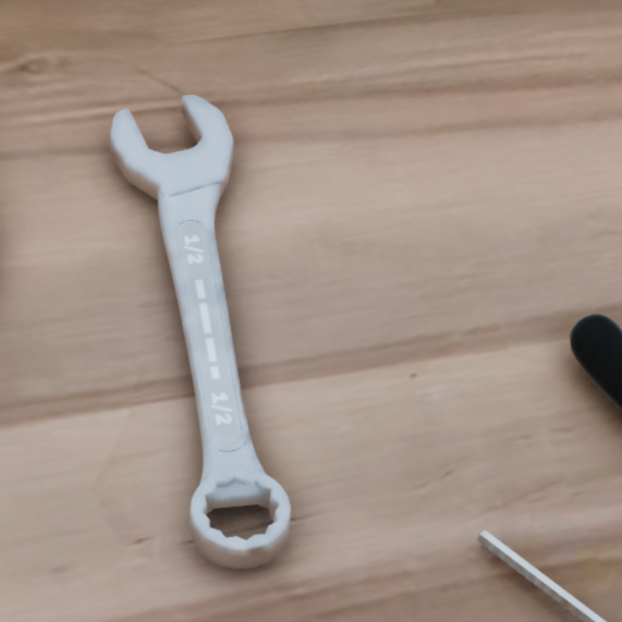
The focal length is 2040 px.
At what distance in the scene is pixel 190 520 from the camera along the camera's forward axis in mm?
400

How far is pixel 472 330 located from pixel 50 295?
0.301ft

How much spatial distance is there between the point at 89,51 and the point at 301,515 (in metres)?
0.144

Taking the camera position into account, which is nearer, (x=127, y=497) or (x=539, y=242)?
(x=127, y=497)

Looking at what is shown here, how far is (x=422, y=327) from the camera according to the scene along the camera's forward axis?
1.454ft

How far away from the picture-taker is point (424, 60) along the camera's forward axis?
50.0 cm

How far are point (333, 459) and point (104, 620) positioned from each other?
0.197 feet

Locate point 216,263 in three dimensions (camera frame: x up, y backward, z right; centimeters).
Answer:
(1.0, -44.3, -2.1)

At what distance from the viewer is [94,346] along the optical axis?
43.3cm

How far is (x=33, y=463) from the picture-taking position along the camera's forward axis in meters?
0.412

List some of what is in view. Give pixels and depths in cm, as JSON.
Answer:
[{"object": "silver wrench", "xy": [180, 173], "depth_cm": 45.9}]

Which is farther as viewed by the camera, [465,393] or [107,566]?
[465,393]

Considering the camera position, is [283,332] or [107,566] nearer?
[107,566]

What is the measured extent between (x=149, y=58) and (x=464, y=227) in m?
0.090

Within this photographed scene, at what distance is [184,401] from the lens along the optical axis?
0.425m

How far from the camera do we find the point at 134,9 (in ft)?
1.656

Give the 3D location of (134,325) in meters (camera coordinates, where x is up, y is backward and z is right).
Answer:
(-0.003, -0.438, -0.038)

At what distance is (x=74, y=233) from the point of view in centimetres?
45.4
